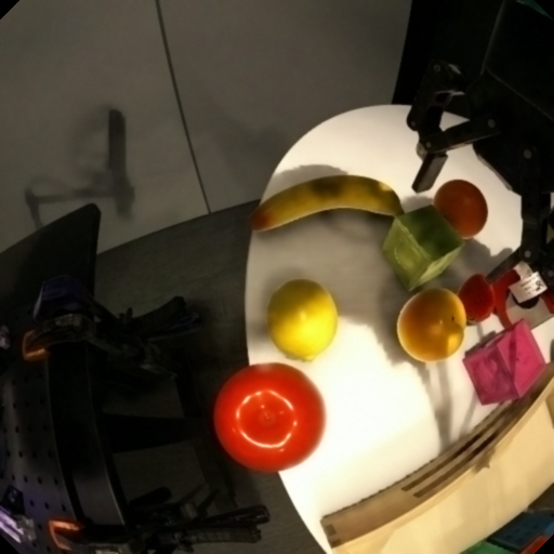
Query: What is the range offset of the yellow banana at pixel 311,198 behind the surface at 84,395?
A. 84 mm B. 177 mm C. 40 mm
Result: A. 84 mm
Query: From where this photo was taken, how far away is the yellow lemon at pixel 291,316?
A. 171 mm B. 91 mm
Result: A. 171 mm
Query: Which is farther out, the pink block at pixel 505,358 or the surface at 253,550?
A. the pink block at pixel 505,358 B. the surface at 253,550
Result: B. the surface at 253,550
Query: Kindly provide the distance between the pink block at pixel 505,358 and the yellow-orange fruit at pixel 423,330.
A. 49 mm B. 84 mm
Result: B. 84 mm
